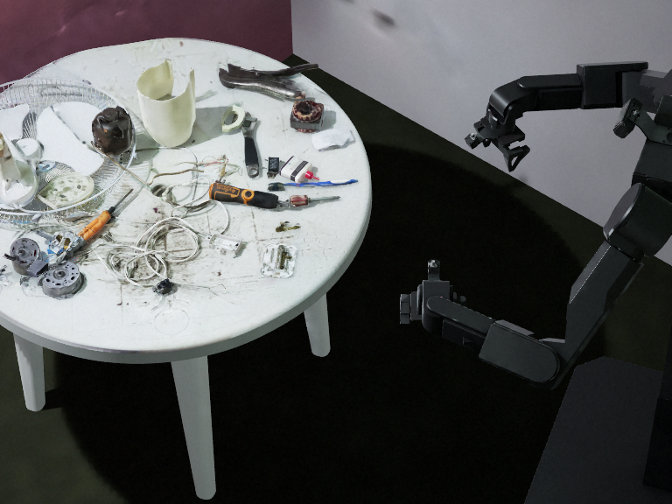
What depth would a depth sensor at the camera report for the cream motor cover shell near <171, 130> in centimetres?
~465 cm.
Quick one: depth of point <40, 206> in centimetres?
~455 cm.
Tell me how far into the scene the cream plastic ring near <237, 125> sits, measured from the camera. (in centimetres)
~473 cm.
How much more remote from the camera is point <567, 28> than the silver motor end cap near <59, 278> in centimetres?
~79 cm.
